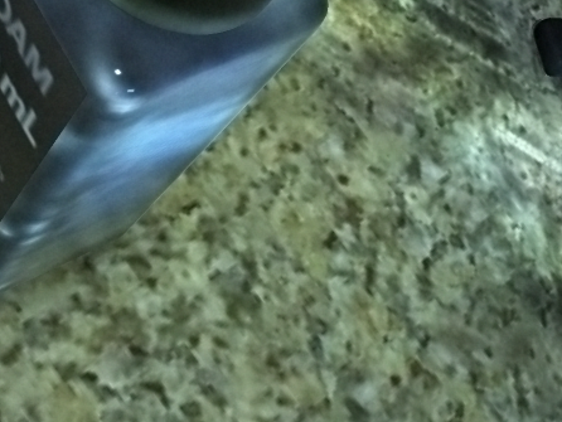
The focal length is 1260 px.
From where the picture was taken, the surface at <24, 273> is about 30.6 centimeters away.
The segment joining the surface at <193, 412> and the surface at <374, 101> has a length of 11.8 centimeters.
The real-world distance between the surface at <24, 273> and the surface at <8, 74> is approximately 8.3 centimeters.
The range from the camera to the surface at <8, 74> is 23.4 centimeters.
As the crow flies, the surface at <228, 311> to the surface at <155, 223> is 3.1 centimeters.
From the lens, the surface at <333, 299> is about 35.8 centimeters away.
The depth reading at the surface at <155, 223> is 34.3 centimeters.
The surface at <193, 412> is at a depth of 32.8 centimeters.
